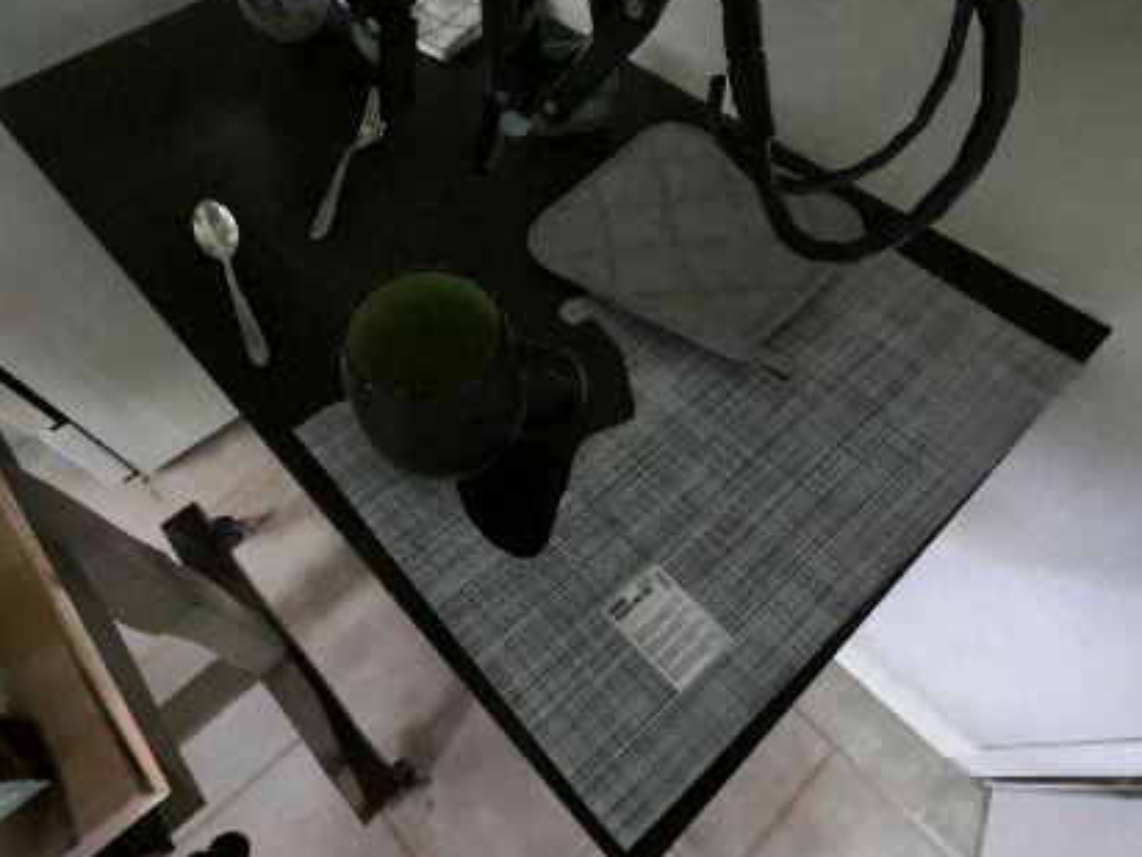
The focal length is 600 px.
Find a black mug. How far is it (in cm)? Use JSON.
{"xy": [464, 364], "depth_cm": 40.8}
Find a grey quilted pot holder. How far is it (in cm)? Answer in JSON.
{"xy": [688, 237], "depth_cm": 46.6}
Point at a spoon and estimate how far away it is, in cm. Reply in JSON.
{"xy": [223, 237], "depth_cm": 50.2}
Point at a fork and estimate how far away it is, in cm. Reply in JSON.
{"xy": [331, 198], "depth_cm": 50.9}
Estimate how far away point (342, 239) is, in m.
0.50
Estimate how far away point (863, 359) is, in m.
0.43
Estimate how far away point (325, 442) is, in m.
0.41
